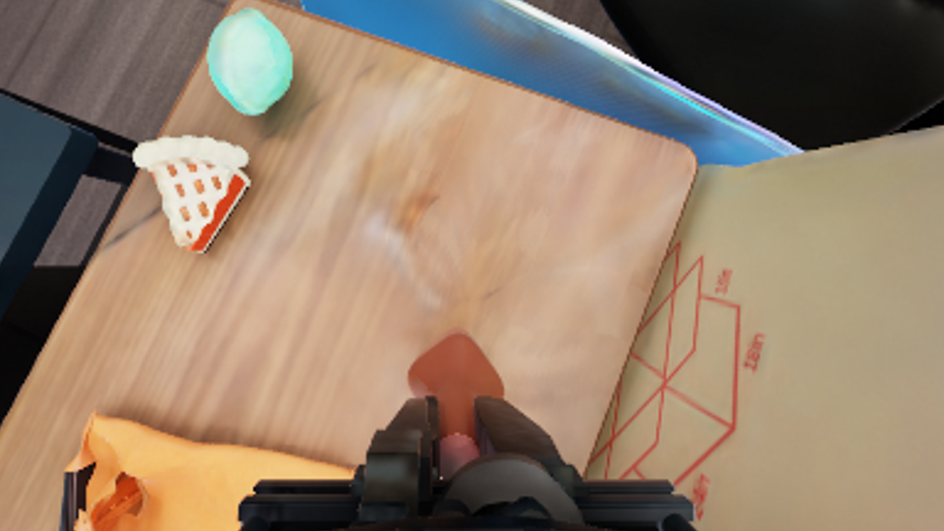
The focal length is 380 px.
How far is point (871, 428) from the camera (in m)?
0.12
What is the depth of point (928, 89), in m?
0.48
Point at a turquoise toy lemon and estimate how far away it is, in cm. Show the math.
Location: (259, 74)
Edges: (220, 90), (280, 30)
Size in pixels = sqrt((280 - 220)^2 + (90 - 30)^2) = 85 px
Actual size ≈ 4.9 cm
Distance from the camera = focal length * actual size / size in pixels = 380 * 4.9 / 85 = 21.9 cm
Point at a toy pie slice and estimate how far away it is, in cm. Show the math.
Location: (180, 173)
Edges: (162, 203), (247, 159)
Size in pixels = sqrt((247 - 162)^2 + (203 - 159)^2) = 96 px
Actual size ≈ 5.8 cm
Distance from the camera = focal length * actual size / size in pixels = 380 * 5.8 / 96 = 23.0 cm
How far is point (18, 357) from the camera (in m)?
0.52
